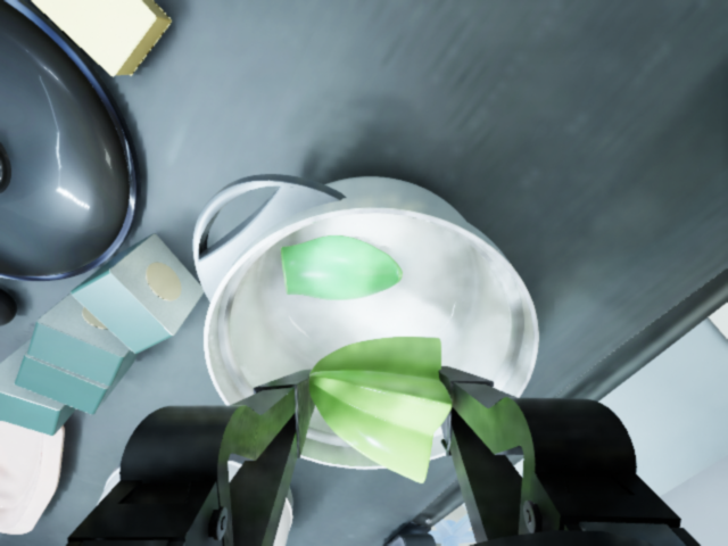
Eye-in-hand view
[request] what's the side-to-side gap from the fingers to the green block at (68, 386)
(in centimeters) Round it. Format: JSON Count right as positive.
[reply] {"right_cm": -14}
[request] How far is the green vegetable at (339, 266) from the tool's pointing line, up or down, in the wrist camera image, in centimeters? Round it. Format: JSON Count up as positive.
[reply] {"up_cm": 5}
[request] Estimate how much forward motion is left before the fingertips draw even with the green vegetable at (339, 266). (in centimeters) Round it. Format: JSON
[reply] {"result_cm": 2}
[request] Looking down the gripper's axis, how far ahead of the tips is the green block at (68, 386), in centimeters? Round it. Format: JSON
[reply] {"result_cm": 2}
[request] From the wrist camera view, is the green vegetable at (339, 266) on the gripper's left side? Format: JSON
[reply] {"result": true}
